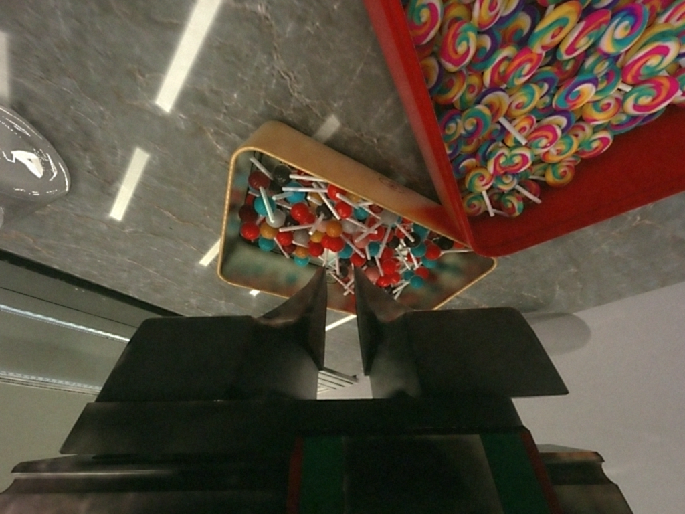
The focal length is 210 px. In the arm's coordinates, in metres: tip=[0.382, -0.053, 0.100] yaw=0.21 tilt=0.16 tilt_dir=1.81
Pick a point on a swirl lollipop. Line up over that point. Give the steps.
Swirl lollipop: pixel (636, 70)
Spot straight below the gripper: (338, 236)
Offset right in the picture ≈ 0.156 m
Offset up in the picture ≈ 0.090 m
Picture right, in the arm's axes = (cos(yaw), sin(yaw)) = (cos(0.21), sin(0.21)) = (0.978, 0.208)
Picture up, in the arm's axes = (-sin(yaw), cos(yaw)) = (-0.208, 0.978)
Move = offset right * picture right + offset up * picture up = 0.156 * (0.978, 0.208) + 0.090 * (-0.208, 0.978) = (0.134, 0.120) m
Target = tip + move = (0.382, -0.053) + (0.134, 0.120) = (0.516, 0.067) m
Distance to move = sqrt(0.134^2 + 0.120^2) = 0.180 m
Lined up before the move (within 0.02 m)? 0.180 >= 0.02, so no
